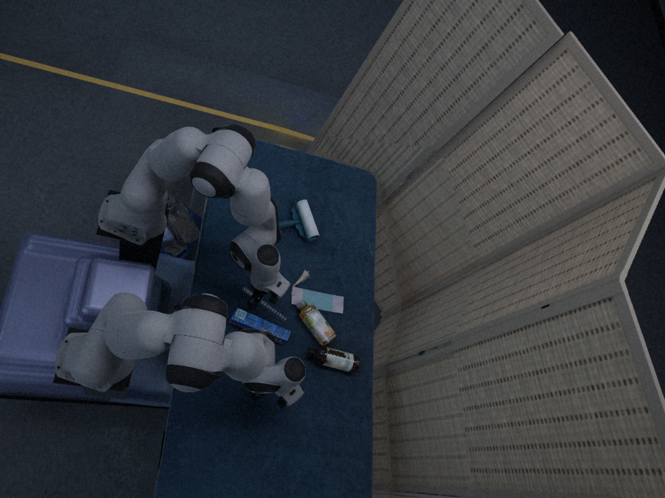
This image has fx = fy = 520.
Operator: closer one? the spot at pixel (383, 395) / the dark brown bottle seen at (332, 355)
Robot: The closer one is the dark brown bottle seen at (332, 355).
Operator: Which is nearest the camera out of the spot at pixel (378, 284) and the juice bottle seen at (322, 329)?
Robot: That would be the juice bottle seen at (322, 329).
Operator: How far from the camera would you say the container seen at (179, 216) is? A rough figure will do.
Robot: Its depth is about 8 ft.
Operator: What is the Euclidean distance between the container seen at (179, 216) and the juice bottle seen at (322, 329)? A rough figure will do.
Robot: The distance is about 3 ft.
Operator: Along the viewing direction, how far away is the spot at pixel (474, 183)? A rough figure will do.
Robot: About 7 ft.
